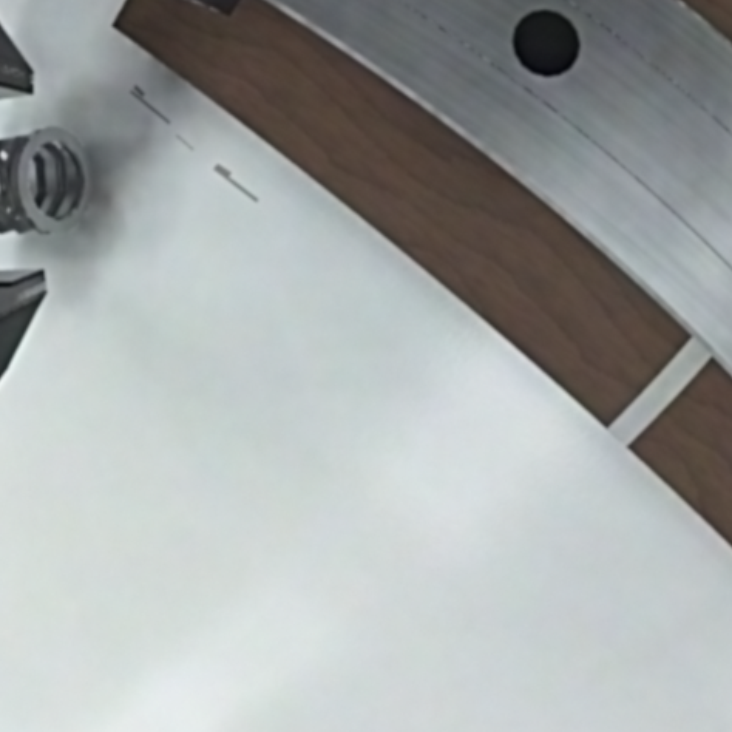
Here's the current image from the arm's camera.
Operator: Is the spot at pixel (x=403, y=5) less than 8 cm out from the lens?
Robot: yep
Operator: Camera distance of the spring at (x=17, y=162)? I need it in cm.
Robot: 11.8
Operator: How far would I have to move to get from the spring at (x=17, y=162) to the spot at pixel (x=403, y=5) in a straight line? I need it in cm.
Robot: 10.6
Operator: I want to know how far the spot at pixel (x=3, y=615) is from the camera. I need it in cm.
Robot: 23.8
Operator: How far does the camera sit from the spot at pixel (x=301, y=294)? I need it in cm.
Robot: 14.1
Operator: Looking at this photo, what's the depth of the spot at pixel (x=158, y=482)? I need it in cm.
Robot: 17.4
